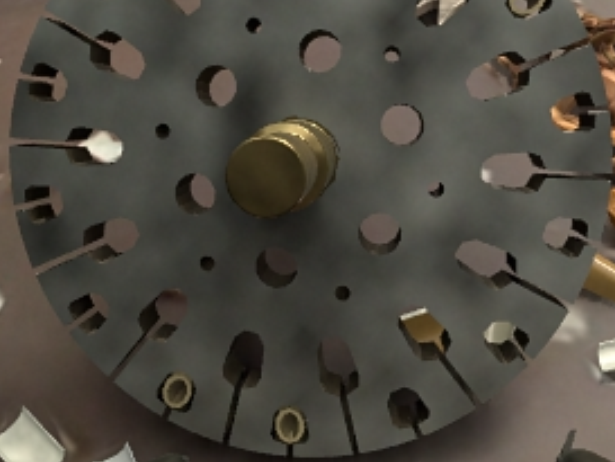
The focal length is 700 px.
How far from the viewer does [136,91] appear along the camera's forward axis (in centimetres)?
13.5

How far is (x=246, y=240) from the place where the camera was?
5.41 inches

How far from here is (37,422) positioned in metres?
0.16

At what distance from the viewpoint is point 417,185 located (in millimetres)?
132

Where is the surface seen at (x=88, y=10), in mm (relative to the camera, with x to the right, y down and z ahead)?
(-46, -43, 133)

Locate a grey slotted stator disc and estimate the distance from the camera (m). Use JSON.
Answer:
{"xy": [323, 165], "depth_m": 0.114}

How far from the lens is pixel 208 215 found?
0.451 feet

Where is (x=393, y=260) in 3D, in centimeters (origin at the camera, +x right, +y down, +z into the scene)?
(1.7, 0.6, 13.5)

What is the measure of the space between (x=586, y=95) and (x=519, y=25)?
0.02 meters

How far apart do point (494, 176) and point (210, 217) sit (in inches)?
4.24

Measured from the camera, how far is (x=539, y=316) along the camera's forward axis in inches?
5.28

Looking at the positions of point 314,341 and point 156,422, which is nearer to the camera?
point 314,341

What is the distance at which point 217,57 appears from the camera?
0.434ft

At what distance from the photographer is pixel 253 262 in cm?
13.8

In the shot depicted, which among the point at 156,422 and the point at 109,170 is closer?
the point at 109,170

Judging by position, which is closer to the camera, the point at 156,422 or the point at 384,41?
the point at 384,41

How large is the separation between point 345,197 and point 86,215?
0.176ft

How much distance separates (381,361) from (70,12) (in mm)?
95
